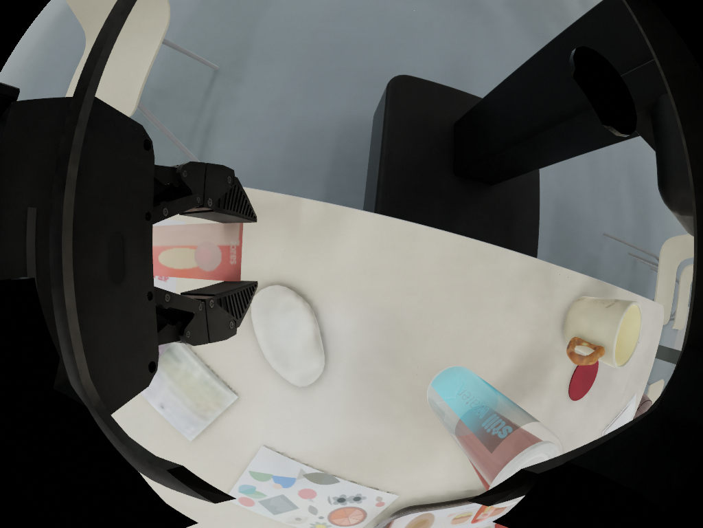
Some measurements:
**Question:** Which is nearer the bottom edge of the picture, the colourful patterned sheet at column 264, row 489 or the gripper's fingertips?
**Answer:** the colourful patterned sheet at column 264, row 489

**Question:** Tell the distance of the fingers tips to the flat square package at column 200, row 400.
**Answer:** 19.4 cm

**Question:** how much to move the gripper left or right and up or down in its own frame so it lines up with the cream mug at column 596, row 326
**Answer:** 40.2 cm right / 9.2 cm down

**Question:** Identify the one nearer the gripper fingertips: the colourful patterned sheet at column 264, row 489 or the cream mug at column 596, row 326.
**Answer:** the colourful patterned sheet

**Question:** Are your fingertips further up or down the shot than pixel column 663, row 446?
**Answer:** up

